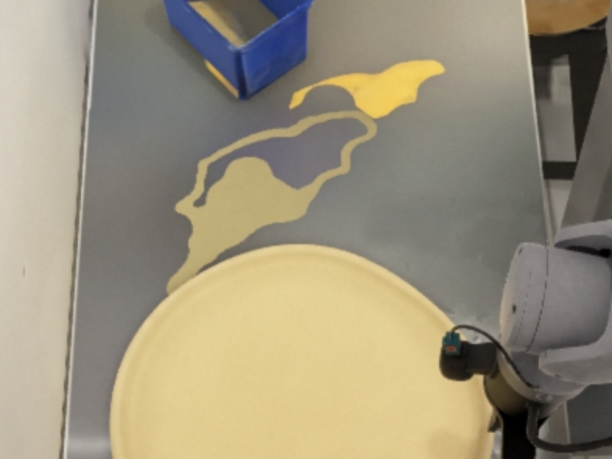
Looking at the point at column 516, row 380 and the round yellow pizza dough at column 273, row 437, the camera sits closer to the point at column 516, row 380.
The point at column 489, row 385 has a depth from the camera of 111.3 centimeters.
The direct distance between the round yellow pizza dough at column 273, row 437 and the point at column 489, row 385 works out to 23.2 centimeters.
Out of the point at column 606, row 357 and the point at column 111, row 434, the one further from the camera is the point at column 111, row 434.
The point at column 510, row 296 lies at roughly 97.5 centimeters from the camera.
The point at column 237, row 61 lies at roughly 136.2 centimeters from the camera.
